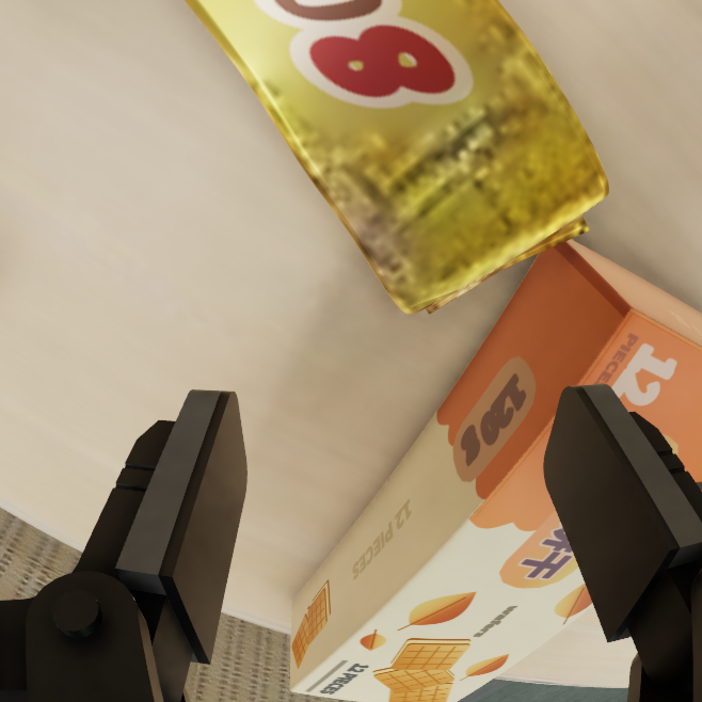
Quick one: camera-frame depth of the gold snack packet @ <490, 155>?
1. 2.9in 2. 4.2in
2
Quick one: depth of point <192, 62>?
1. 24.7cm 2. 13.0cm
2
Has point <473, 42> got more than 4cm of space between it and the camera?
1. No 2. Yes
2
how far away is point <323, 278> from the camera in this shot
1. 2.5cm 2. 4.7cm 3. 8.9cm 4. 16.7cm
4
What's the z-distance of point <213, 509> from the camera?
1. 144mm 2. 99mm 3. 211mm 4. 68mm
4
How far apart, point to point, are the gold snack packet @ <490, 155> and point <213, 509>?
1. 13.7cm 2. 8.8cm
2
